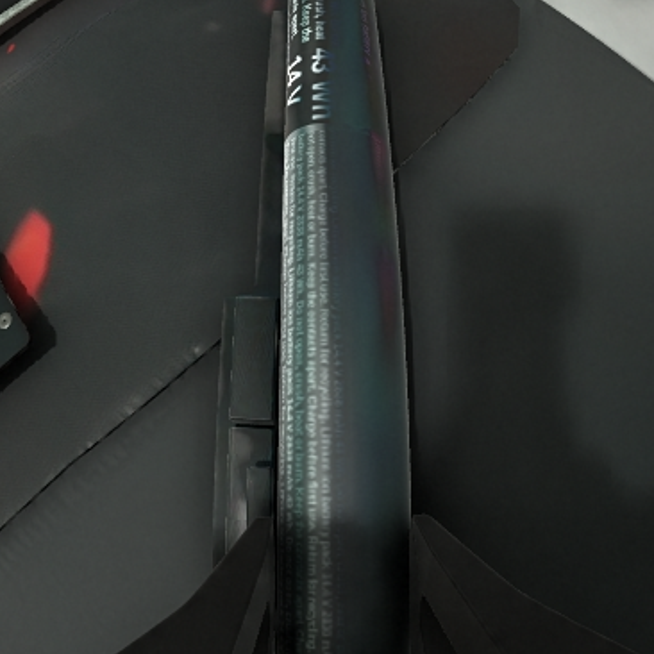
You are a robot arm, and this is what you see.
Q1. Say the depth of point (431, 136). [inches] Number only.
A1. 5.6

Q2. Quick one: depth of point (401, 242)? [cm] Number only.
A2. 13.5

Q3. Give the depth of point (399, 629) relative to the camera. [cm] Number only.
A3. 9.0

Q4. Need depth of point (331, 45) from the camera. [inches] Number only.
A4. 4.8

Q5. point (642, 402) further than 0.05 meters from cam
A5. yes

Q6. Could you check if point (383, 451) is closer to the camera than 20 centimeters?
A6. yes

